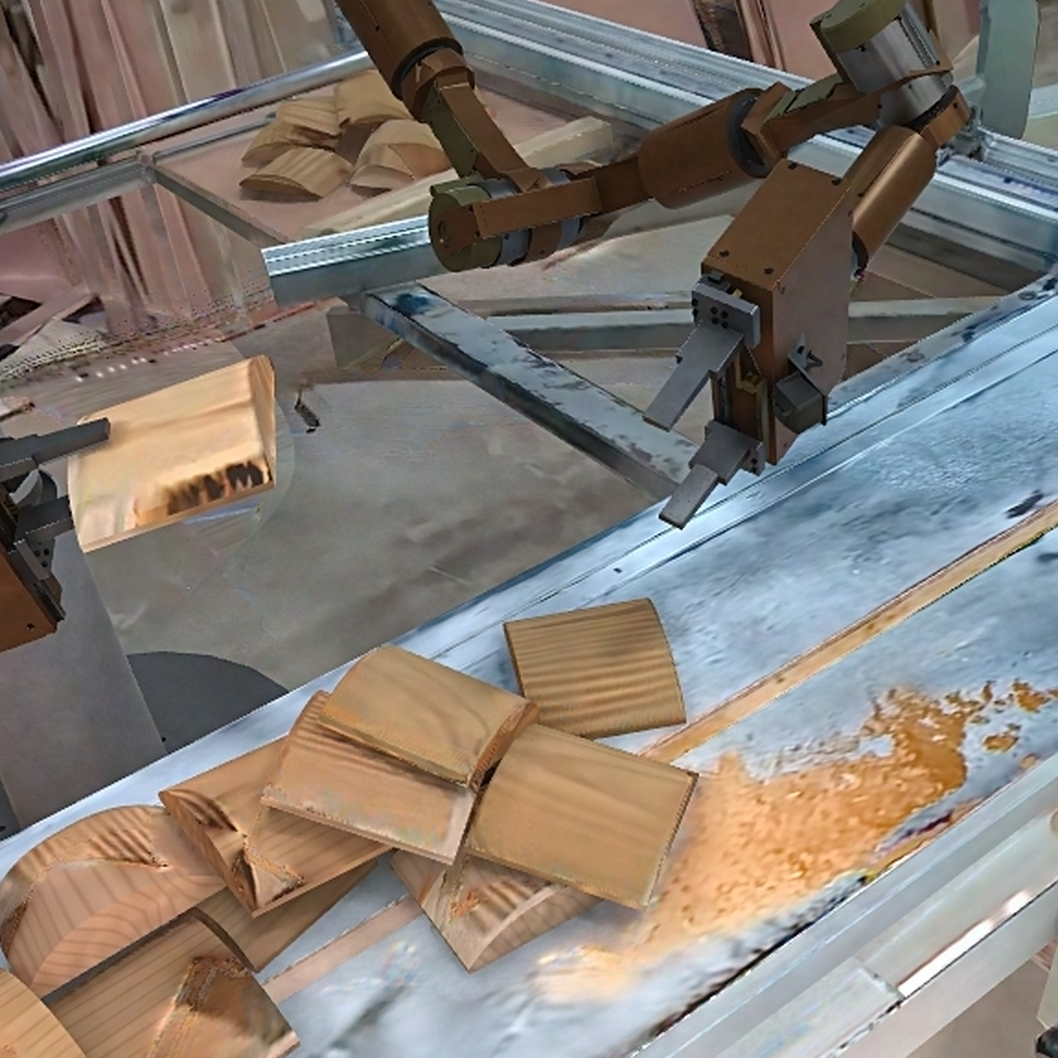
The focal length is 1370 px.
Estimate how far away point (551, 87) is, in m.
1.773
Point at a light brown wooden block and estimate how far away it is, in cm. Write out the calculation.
Pixel: (602, 799)
Endpoints: (489, 782), (671, 842)
Span in pixels = sqrt((671 - 489)^2 + (842 - 782)^2) = 192 px
True span ≈ 10.8 cm
Depth = focal length * true span / span in pixels = 1370 * 10.8 / 192 = 77.1 cm
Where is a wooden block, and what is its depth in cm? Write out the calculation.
Pixel: (201, 453)
Endpoints: (68, 489), (273, 419)
Span in pixels = sqrt((273 - 68)^2 + (489 - 419)^2) = 217 px
True span ≈ 11.2 cm
Depth = focal length * true span / span in pixels = 1370 * 11.2 / 217 = 70.7 cm
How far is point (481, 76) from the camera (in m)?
1.979
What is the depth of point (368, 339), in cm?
225.9
